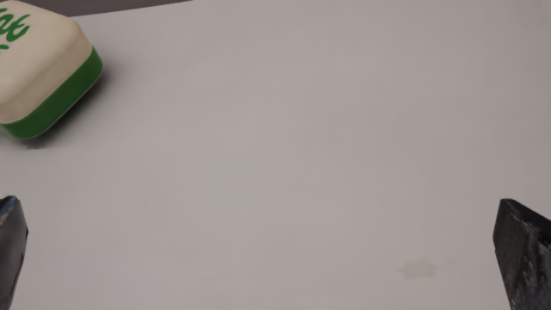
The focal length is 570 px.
Query: camera to the surface at (319,232) distance pls
Result: about 12.0 inches
Query: How far does the camera sit from the surface at (225,167)?
Result: about 13.7 inches
Query: Tell me how far into the scene the surface at (279,166) sits, measured from the camera.
Result: about 13.3 inches
Query: Estimate the distance from the camera to the surface at (303,244).
Result: about 11.9 inches
